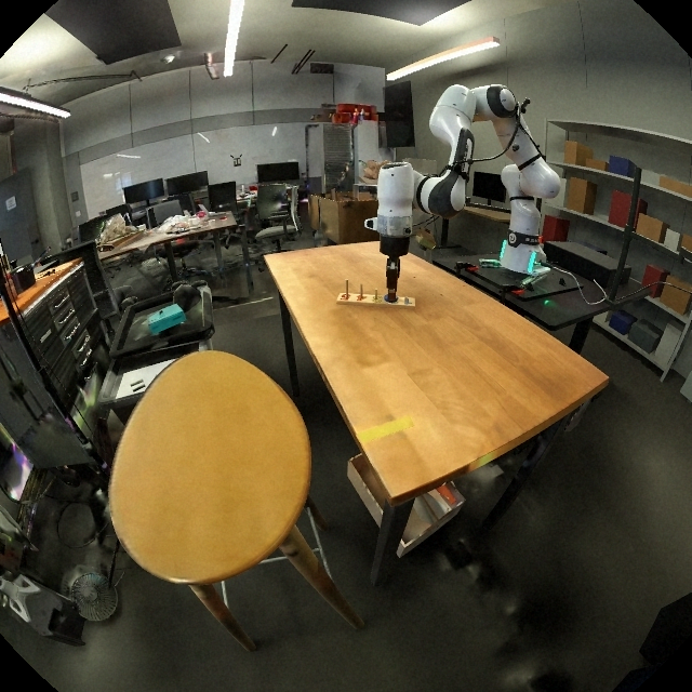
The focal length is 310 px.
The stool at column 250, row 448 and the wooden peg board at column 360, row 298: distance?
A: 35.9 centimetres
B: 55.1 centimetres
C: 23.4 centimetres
B
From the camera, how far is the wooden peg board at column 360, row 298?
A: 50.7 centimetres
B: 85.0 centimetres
B
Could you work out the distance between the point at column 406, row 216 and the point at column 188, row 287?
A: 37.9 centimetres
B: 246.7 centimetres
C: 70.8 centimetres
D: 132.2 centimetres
D
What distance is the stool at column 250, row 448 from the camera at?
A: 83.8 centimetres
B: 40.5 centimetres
B
